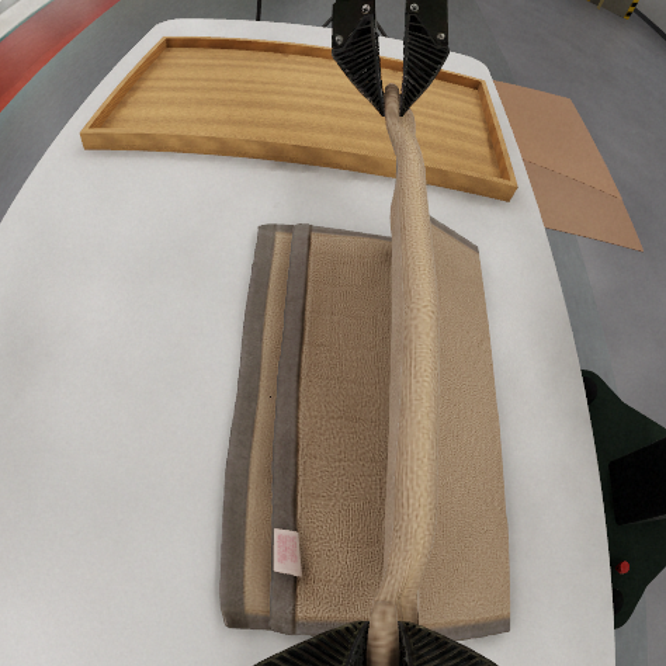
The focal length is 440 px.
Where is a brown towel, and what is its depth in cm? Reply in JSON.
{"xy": [384, 495], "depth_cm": 28.5}
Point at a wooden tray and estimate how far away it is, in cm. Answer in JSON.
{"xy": [262, 44], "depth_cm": 52.2}
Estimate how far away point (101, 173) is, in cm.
37.3
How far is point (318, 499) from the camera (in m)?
0.27
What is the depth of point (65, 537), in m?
0.22
